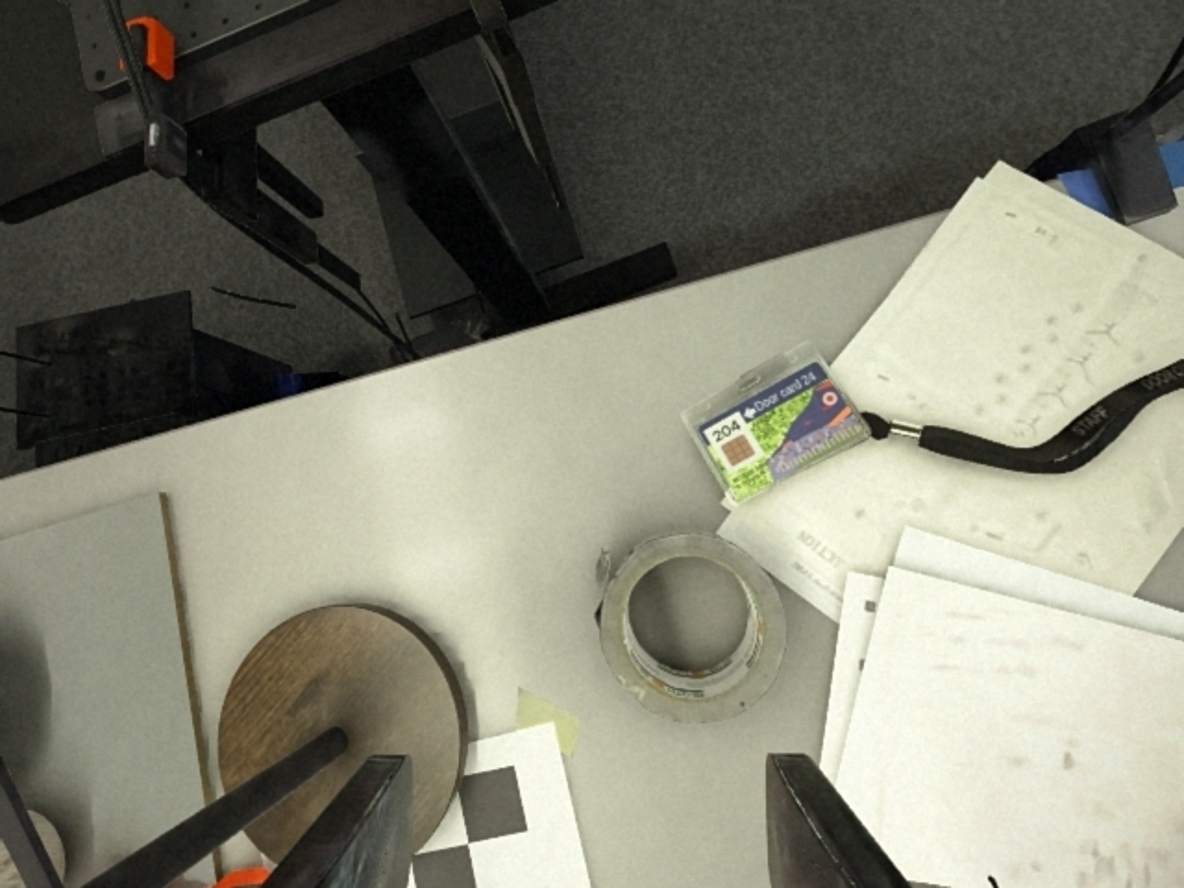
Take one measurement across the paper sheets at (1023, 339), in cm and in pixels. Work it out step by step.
Actual size ≈ 16.3 cm
Edge pixels: (954, 429), (1115, 222)
Size in pixels = √((1115 - 954)² + (429 - 222)²) = 262 px
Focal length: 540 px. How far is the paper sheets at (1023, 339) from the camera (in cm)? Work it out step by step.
Depth = focal length · actual size / size in pixels = 540 · 16.3 / 262 = 33.6 cm
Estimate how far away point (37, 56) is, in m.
0.40
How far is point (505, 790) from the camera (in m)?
0.35
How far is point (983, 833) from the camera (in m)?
0.30
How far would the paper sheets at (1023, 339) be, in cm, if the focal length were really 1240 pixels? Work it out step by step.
Depth = focal length · actual size / size in pixels = 1240 · 16.3 / 262 = 77.1 cm
